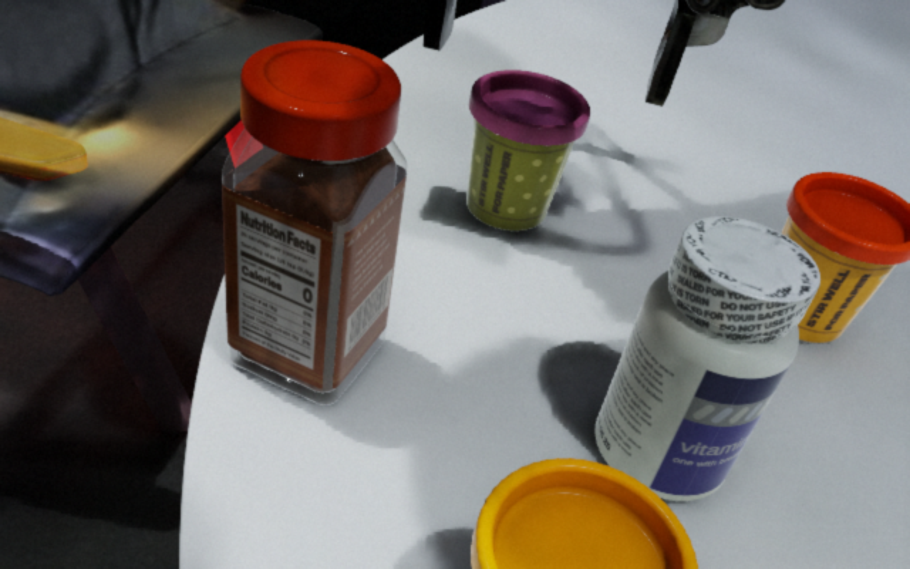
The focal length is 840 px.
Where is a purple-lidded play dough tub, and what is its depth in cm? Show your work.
Location: (514, 192)
Edges: (469, 169), (555, 189)
Size in the image = sqrt((555 - 469)^2 + (189 - 169)^2) = 88 px
Physical size: about 3.8 cm
Depth = focal length * physical size / size in the image = 840 * 3.8 / 88 = 36.3 cm
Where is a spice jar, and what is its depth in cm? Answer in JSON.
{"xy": [314, 235], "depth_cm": 23.7}
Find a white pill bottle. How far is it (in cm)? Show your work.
Location: (676, 417)
Edges: (618, 364), (756, 423)
Size in the image = sqrt((756 - 618)^2 + (423 - 364)^2) = 150 px
Physical size: about 4.5 cm
Depth = focal length * physical size / size in the image = 840 * 4.5 / 150 = 25.2 cm
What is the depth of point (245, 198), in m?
0.241
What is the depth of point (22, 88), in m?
1.042
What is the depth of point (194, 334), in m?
1.306
